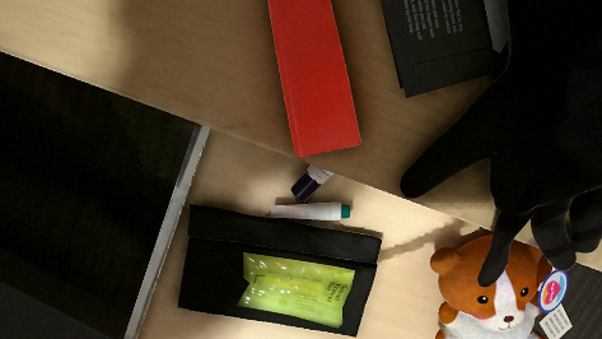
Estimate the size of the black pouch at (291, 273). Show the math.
Actual size: about 16.9 cm
Opposite edges: (186, 256), (372, 286)
Size in the image = sqrt((372 - 186)^2 + (286 - 256)^2) = 188 px
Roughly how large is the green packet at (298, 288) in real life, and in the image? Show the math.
Actual size: about 9.6 cm
Opposite edges: (243, 276), (346, 299)
Size in the image = sqrt((346 - 243)^2 + (299 - 276)^2) = 106 px
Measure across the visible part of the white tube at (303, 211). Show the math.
Actual size: about 6.1 cm
Opposite edges: (271, 211), (342, 211)
Size in the image = 342 - 271 = 71 px
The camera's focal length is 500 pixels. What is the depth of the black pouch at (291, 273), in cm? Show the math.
Depth = focal length * actual size / size in the image = 500 * 16.9 / 188 = 44.9 cm
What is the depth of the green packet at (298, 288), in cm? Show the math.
Depth = focal length * actual size / size in the image = 500 * 9.6 / 106 = 45.3 cm
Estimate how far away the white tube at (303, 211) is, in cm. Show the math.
Depth = focal length * actual size / size in the image = 500 * 6.1 / 71 = 43.0 cm
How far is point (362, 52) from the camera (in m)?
0.308
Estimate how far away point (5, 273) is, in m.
0.982
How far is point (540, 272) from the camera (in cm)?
42.0
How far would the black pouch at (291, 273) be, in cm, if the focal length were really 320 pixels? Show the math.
Depth = focal length * actual size / size in the image = 320 * 16.9 / 188 = 28.8 cm
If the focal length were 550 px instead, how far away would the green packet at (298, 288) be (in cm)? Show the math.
Depth = focal length * actual size / size in the image = 550 * 9.6 / 106 = 49.8 cm
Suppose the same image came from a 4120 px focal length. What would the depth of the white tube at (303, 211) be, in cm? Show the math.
Depth = focal length * actual size / size in the image = 4120 * 6.1 / 71 = 354.0 cm
